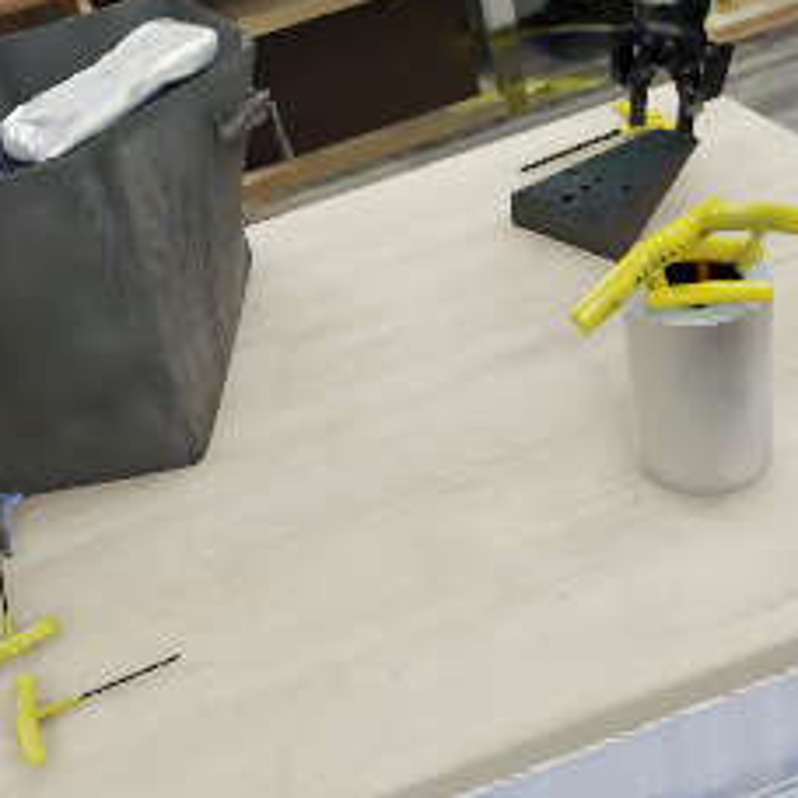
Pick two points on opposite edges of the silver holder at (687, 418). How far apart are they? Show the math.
Physical size ≈ 9.4 cm
Edges: (630, 390), (772, 390)
Size in the image = 772 − 630 = 142 px
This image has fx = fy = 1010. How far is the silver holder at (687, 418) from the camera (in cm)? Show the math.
Depth = focal length × physical size ÷ size in the image = 1010 × 9.4 ÷ 142 = 66.9 cm
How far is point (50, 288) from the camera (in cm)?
81.8
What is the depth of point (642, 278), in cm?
65.7
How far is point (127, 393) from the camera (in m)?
0.87
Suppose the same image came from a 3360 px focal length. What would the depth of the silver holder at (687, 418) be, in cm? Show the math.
Depth = focal length × physical size ÷ size in the image = 3360 × 9.4 ÷ 142 = 222.4 cm
